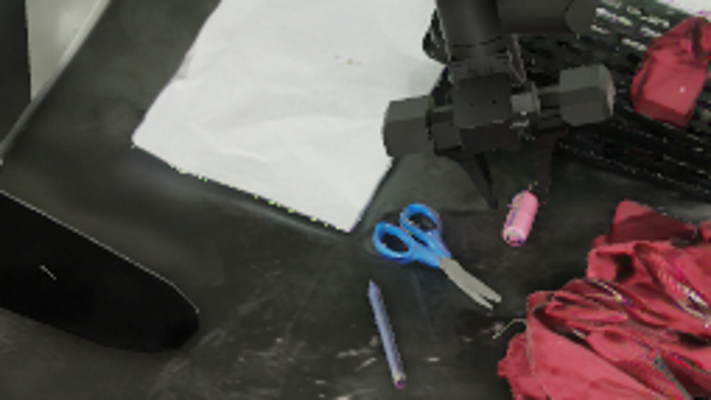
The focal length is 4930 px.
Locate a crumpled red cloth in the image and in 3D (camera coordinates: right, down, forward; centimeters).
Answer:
(639, 356), at (22.2, 12.2, 384.9)

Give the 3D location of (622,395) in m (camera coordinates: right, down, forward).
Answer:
(0.207, 0.152, 3.823)

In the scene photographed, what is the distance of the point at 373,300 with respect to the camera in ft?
13.064

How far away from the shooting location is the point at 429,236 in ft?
13.223

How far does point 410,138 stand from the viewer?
3.980m

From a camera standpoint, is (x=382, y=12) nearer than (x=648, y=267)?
No

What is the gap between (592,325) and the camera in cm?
386.7

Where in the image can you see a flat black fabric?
[146,323]

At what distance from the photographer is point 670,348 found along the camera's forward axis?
12.741 feet

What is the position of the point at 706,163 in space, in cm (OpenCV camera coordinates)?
(28.8, -3.0, 404.3)

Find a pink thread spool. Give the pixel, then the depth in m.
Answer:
[522,219], 4.027 m

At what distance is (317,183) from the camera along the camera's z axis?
4.073 meters

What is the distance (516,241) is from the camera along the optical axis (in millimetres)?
4029

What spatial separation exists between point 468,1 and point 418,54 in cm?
25.0

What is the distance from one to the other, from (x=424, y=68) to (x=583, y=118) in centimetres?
24.0

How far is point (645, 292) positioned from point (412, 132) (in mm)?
229

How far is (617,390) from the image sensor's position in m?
3.829

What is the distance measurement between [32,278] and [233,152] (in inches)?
8.44

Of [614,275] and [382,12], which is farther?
[382,12]
